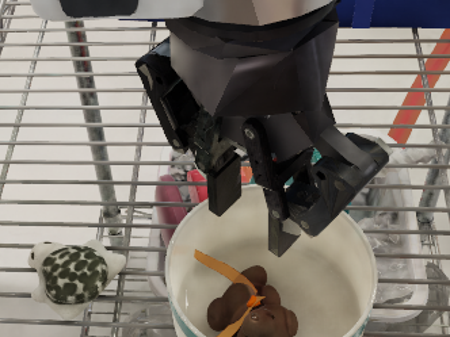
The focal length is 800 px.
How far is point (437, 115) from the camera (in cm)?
157.9
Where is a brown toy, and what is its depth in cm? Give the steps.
Position in the image: (250, 313)
Edge pixels: (207, 309), (279, 294)
Size in pixels = sqrt((279 - 207)^2 + (309 - 294)^2) = 74 px
Actual size: about 4.6 cm
Depth = focal length * actual size / size in pixels = 800 * 4.6 / 74 = 49.7 cm
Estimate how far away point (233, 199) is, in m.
0.468
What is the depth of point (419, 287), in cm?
102.1
